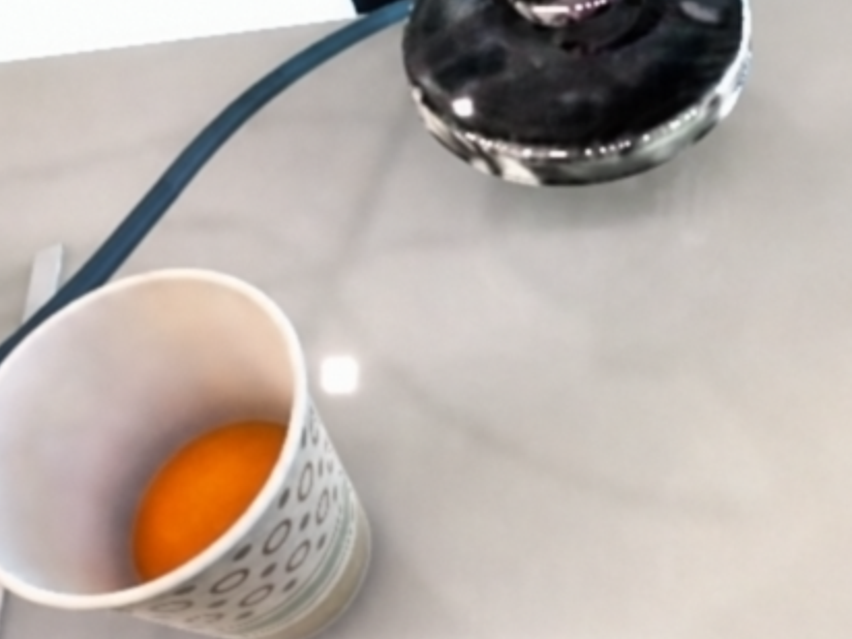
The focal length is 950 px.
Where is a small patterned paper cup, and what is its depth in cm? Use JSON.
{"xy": [137, 348], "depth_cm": 27.1}
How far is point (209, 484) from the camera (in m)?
0.270
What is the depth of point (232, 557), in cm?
22.0
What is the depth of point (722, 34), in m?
0.334
